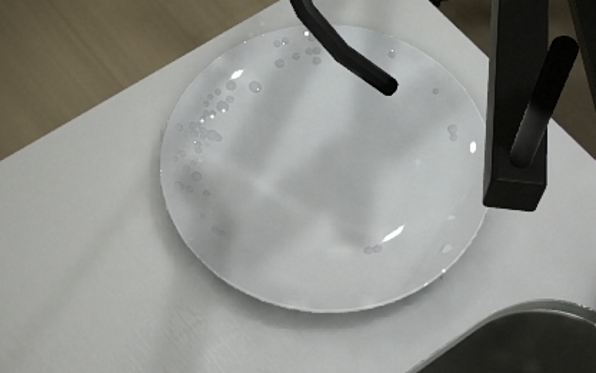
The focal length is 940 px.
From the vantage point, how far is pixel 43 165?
0.789 metres

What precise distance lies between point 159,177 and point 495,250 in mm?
281

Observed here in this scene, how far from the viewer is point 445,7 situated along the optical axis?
206.3cm

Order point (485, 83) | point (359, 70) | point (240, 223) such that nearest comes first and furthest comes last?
1. point (359, 70)
2. point (240, 223)
3. point (485, 83)

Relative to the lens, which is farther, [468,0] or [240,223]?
[468,0]

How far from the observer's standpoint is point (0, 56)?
6.546 feet

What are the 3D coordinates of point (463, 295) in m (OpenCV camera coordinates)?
(0.130, 0.086, 0.731)

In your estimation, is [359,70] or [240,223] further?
[240,223]

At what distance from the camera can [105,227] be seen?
2.496 ft

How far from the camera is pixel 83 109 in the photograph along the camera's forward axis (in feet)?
6.337

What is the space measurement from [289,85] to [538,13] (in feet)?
1.534

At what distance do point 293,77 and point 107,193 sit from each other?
0.186 meters

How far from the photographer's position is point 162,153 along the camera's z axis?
763 millimetres

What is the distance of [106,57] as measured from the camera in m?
1.994

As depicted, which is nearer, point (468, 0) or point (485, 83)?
point (485, 83)

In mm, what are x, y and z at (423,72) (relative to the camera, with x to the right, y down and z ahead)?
(109, -99, 810)

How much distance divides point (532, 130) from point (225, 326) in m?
0.452

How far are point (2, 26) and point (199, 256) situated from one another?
147.6cm

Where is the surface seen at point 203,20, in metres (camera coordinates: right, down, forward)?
(-0.201, -0.356, 2.043)

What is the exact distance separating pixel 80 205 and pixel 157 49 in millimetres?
1277

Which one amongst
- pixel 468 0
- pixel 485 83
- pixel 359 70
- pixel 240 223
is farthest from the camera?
pixel 468 0

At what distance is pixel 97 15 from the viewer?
2049mm

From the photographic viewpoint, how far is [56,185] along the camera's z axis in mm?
780
